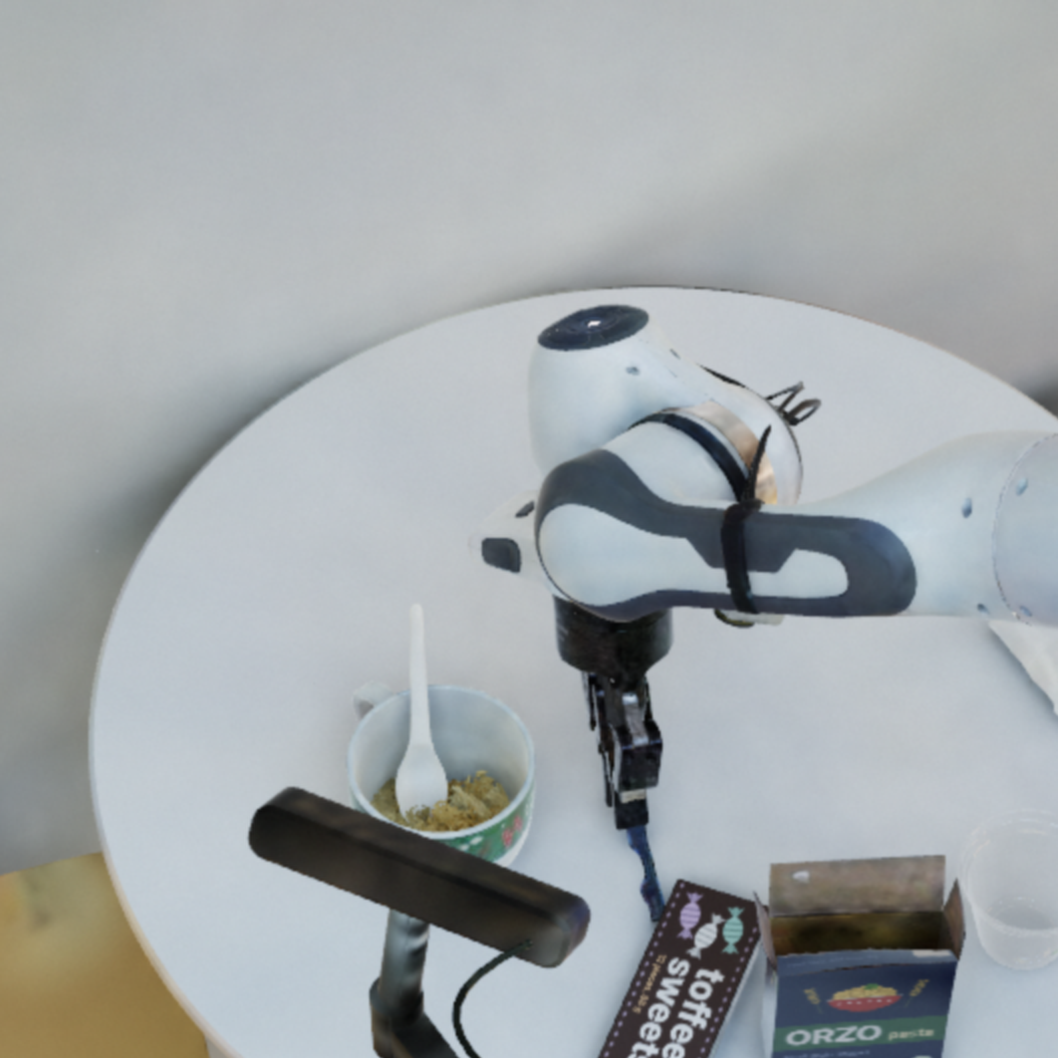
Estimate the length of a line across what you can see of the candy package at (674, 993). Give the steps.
Physical span: about 6.7 cm
Edges: (634, 976), (730, 1018)
Apparent span = sqrt((730 - 634)^2 + (1018 - 976)^2) = 105 px
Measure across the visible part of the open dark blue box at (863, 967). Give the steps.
Physical span: about 11.9 cm
Edges: (765, 973), (957, 962)
Apparent span = sqrt((957 - 765)^2 + (973 - 962)^2) = 192 px
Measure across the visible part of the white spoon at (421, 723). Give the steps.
Physical span: about 13.9 cm
Edges: (421, 604), (421, 809)
Apparent span = 809 - 604 = 205 px
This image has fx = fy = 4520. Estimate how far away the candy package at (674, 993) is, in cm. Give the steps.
Depth = focal length * physical span / apparent span = 4520 * 6.7 / 105 = 288.4 cm
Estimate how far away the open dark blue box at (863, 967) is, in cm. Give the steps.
Depth = focal length * physical span / apparent span = 4520 * 11.9 / 192 = 280.1 cm
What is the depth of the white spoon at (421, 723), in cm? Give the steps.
Depth = focal length * physical span / apparent span = 4520 * 13.9 / 205 = 306.5 cm
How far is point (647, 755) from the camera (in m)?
2.831
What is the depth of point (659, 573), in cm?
261.8
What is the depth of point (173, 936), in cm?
288.3
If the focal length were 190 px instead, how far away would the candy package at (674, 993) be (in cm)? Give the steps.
Depth = focal length * physical span / apparent span = 190 * 6.7 / 105 = 12.1 cm
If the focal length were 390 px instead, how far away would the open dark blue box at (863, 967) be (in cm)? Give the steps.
Depth = focal length * physical span / apparent span = 390 * 11.9 / 192 = 24.2 cm
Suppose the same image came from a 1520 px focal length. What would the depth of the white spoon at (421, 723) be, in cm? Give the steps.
Depth = focal length * physical span / apparent span = 1520 * 13.9 / 205 = 103.1 cm
